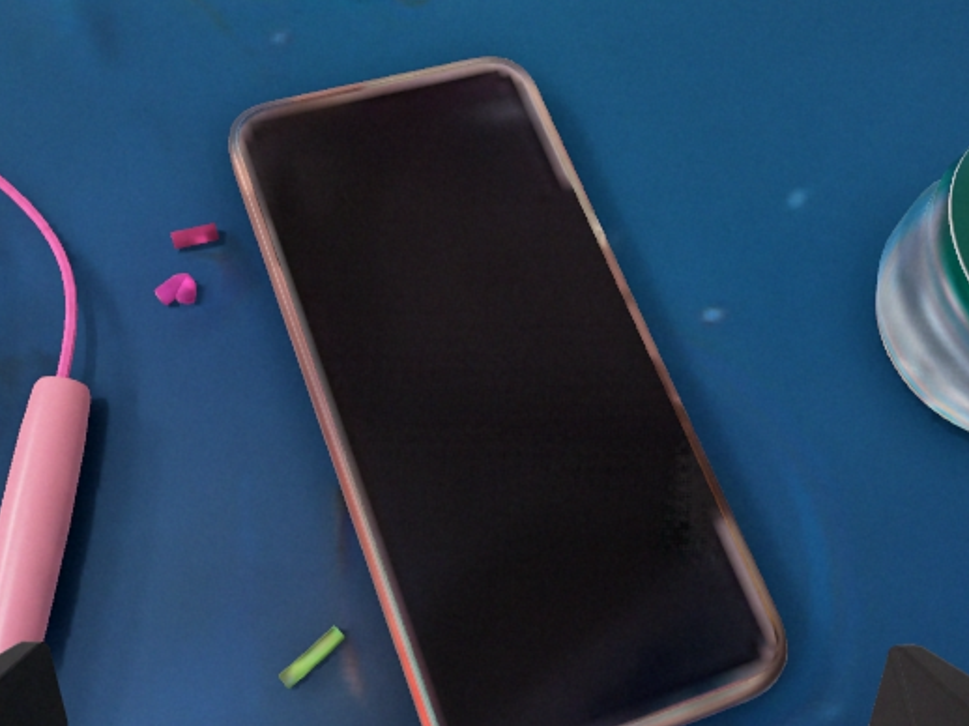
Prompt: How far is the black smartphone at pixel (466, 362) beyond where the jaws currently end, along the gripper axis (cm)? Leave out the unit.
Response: 12.1

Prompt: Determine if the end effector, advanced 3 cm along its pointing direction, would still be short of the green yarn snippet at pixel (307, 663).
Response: Yes

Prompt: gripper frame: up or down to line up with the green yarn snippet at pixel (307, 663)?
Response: down

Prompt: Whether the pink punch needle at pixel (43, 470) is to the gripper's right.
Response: No

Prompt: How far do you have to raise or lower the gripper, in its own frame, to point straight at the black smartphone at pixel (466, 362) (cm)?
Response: down by 2.1

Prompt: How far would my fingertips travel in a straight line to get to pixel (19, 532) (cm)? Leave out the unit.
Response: 12.1

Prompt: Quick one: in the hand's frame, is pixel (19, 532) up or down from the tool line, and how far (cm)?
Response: down by 3.7

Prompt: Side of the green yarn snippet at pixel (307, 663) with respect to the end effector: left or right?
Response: left

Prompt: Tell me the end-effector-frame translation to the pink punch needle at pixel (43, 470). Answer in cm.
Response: left by 8.4, down by 3.0 and forward by 8.7

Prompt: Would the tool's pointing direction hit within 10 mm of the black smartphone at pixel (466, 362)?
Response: No

